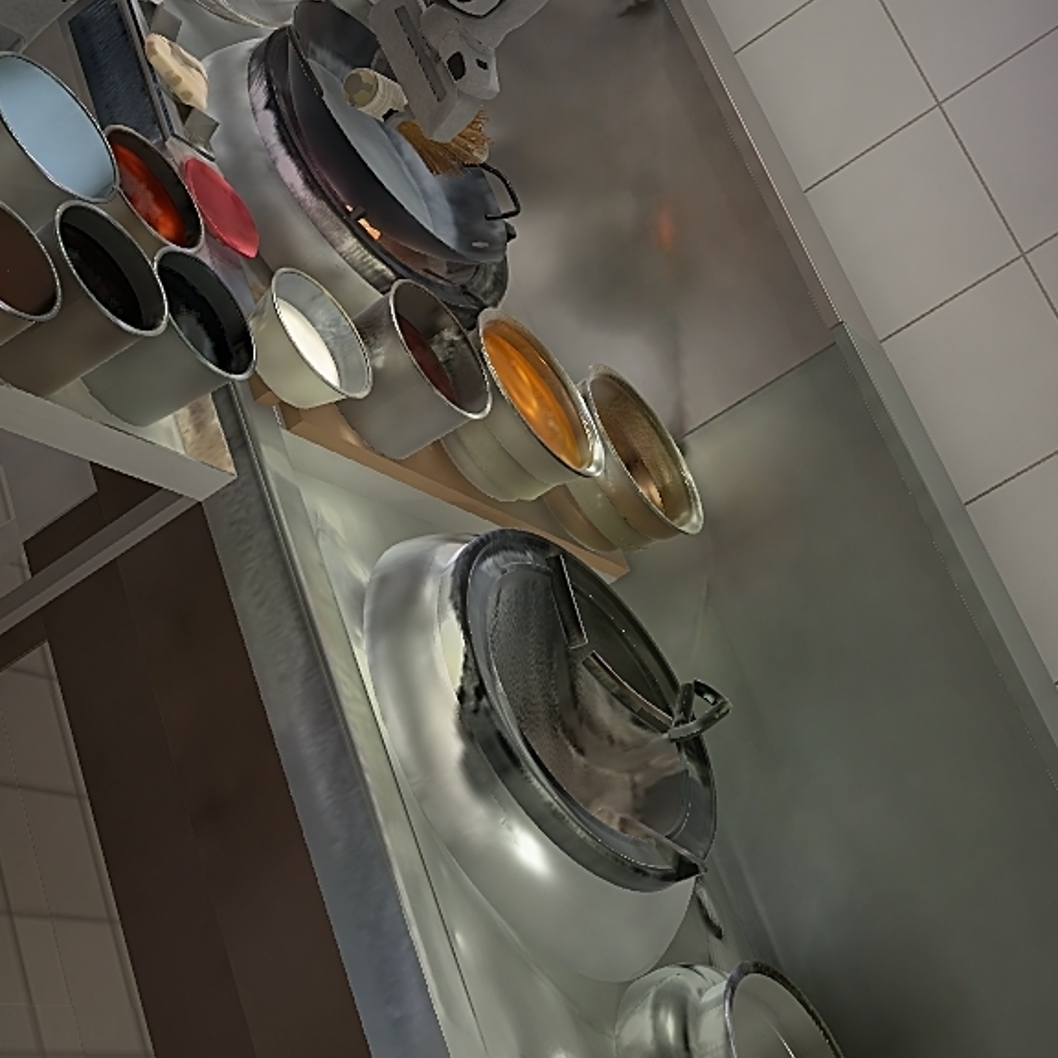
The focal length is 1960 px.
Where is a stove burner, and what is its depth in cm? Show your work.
Position in the image: (566, 796)
Edges: (371, 574), (694, 883)
Size in the image = √((694 - 371)² + (883 - 574)²) = 447 px
Actual size ≈ 53.0 cm
Depth = focal length · actual size / size in the image = 1960 · 53.0 / 447 = 232.4 cm
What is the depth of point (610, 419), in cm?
289.7
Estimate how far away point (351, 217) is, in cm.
258.3
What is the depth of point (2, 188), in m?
1.907
